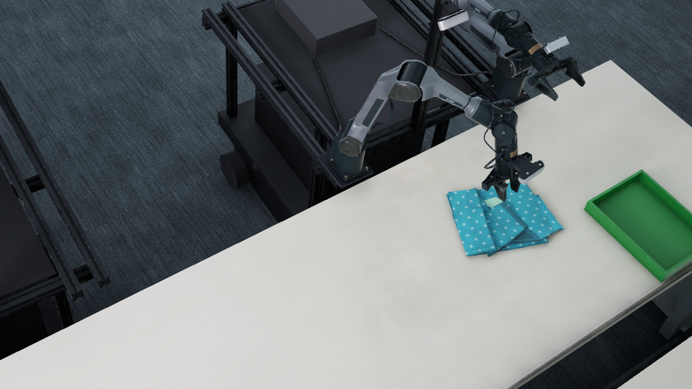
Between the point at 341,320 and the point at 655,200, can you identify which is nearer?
the point at 341,320

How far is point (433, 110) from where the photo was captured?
386.4 centimetres

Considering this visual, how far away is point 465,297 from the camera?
2390 mm

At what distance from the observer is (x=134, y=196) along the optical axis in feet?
11.293

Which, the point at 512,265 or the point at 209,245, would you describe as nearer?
the point at 512,265

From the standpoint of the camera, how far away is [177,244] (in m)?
3.325

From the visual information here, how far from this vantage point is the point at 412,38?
9.850 feet

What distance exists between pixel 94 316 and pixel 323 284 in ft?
1.884

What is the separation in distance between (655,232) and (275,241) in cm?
105.3

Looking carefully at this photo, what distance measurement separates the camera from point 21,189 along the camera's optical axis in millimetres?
2460

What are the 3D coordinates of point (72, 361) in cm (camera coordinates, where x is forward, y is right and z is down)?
(217.9, -64.4, 39.4)

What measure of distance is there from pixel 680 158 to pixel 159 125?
197.2 cm

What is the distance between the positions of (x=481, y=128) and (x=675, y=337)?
3.716ft

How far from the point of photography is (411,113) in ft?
9.151

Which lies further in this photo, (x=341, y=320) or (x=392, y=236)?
(x=392, y=236)

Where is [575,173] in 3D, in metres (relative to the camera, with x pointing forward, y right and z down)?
(2.696, 0.667, -0.062)

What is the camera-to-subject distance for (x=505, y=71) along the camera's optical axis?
2.719 m
